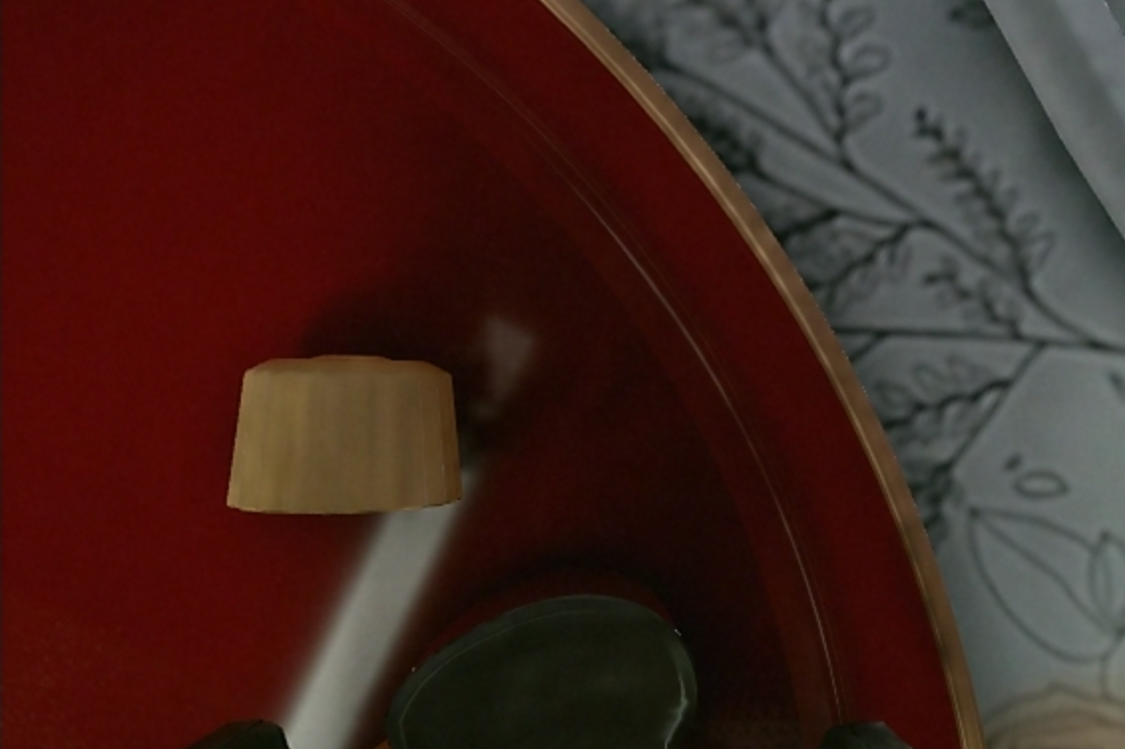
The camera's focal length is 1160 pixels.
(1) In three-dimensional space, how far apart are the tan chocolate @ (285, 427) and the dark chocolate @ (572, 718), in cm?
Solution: 4.5cm
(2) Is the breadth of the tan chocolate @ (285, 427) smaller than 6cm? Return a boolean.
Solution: true
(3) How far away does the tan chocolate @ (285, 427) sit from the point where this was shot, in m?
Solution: 0.121m
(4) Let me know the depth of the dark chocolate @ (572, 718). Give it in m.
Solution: 0.129m
